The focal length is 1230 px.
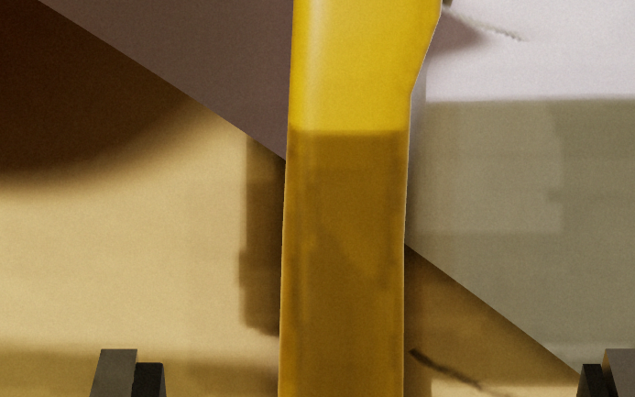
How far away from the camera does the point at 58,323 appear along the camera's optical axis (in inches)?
8.20

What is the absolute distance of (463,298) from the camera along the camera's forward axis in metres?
0.206

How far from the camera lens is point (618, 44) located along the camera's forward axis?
0.590ft

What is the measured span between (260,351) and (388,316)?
3.2 centimetres

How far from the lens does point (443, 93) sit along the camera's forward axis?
18.2 cm

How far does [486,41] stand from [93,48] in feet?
0.189

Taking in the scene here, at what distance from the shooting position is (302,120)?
0.570 feet

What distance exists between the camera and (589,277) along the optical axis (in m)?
0.200

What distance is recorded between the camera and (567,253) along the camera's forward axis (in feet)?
0.648

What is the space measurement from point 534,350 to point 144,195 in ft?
0.237

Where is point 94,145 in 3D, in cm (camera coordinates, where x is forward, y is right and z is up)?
(18.9, -3.4, 0.8)

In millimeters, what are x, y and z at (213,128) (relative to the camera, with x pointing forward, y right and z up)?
(188, -16, 11)

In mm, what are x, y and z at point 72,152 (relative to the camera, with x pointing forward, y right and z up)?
(190, -38, 7)

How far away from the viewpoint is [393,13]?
0.166 metres

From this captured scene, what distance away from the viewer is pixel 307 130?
0.174 m

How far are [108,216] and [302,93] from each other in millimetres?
44

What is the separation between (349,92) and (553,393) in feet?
0.254
